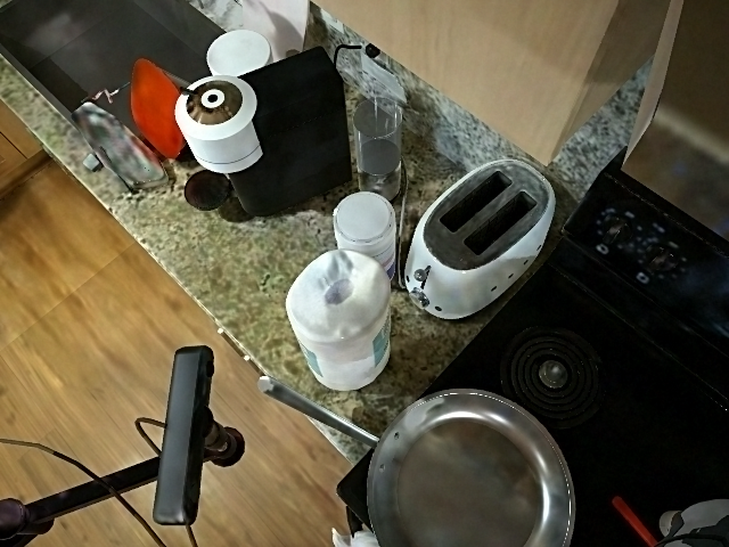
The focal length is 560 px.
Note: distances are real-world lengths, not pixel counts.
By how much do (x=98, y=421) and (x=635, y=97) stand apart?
1.842 metres

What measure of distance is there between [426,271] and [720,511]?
50.8cm

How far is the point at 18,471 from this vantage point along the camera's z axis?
72.19 inches

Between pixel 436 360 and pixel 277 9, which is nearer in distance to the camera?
pixel 436 360

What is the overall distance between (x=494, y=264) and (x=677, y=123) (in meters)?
0.701

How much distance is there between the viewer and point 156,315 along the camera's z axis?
2033 millimetres

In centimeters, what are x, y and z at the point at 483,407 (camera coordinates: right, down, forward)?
(19.6, 22.1, 92.6)

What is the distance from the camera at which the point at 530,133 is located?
516mm

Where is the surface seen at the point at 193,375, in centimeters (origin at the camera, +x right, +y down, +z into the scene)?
(-17.6, 10.4, 57.6)

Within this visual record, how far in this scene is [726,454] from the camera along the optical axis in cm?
90.7

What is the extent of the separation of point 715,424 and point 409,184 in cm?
71.3

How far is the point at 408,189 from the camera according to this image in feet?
3.950

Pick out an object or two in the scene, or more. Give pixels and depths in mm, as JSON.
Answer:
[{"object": "silver metal pan", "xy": [497, 480], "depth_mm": 892}, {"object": "clear container", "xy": [383, 164], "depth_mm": 1046}, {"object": "red spatula", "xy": [631, 517], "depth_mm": 866}, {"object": "white toaster", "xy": [450, 248], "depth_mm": 928}, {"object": "stove coil", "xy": [553, 378], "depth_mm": 958}, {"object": "black box", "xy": [283, 106], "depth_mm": 937}]

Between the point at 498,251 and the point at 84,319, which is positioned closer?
the point at 498,251

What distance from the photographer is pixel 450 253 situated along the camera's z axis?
0.925m

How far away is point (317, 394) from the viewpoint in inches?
40.77

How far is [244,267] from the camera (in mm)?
1148

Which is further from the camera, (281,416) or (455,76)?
(281,416)
